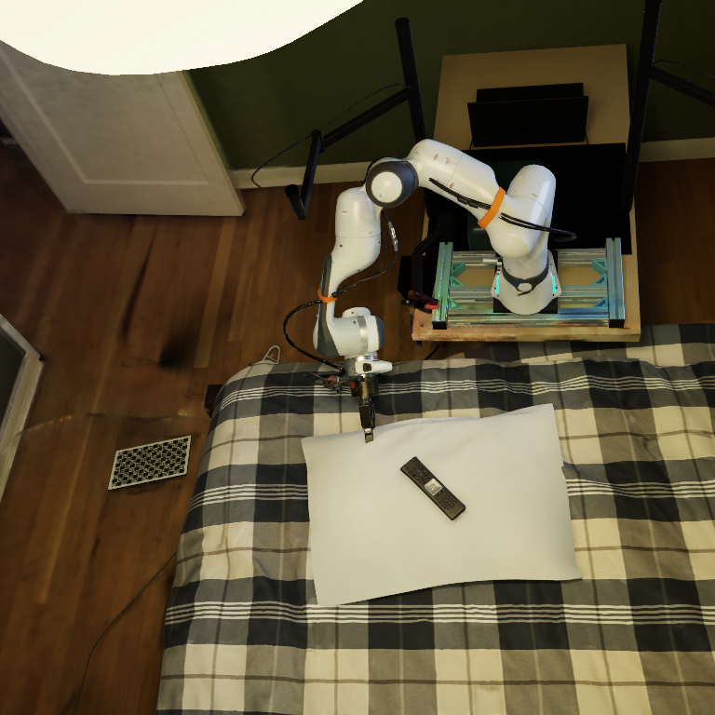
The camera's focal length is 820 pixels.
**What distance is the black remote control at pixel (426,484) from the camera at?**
Close to 6.5 feet.

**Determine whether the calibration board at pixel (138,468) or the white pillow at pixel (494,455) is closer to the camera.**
The closer one is the white pillow.

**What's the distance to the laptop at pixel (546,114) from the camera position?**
The camera is 7.9 feet from the laptop at pixel (546,114).

